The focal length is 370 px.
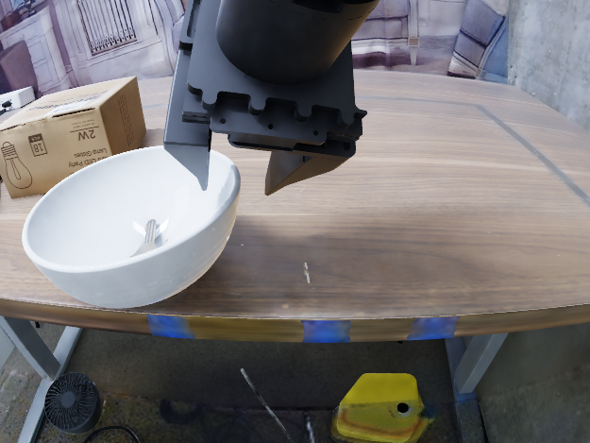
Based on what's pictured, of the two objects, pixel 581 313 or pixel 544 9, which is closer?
pixel 581 313

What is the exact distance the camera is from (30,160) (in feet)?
1.064

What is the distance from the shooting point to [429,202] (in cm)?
31.4

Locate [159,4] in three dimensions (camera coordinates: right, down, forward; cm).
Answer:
(-32.4, -51.9, 73.3)

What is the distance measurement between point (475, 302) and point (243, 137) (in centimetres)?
17.4

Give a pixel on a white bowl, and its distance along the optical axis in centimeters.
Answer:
(57, 234), 21.1 centimeters

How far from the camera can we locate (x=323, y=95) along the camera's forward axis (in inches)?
6.09

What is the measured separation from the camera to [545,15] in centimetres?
62.3

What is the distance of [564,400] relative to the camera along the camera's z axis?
22.09 inches

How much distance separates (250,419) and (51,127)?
37.92 inches

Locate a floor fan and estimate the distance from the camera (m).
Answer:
(77, 417), 0.889 m

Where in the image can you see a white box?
(22,99)

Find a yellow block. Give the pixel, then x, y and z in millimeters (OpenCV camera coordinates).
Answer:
(382, 427), at (238, 559, 874)

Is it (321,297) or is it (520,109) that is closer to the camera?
(321,297)

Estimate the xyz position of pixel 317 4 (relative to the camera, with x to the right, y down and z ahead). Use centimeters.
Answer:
(0.7, -7.0, 10.4)

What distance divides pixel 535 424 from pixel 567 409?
0.451ft

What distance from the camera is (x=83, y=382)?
3.274 ft

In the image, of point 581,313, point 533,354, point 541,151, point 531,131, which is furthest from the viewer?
point 533,354

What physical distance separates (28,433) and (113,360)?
1.381ft

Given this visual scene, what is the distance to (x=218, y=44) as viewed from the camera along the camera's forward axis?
144 mm

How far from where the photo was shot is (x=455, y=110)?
21.90 inches
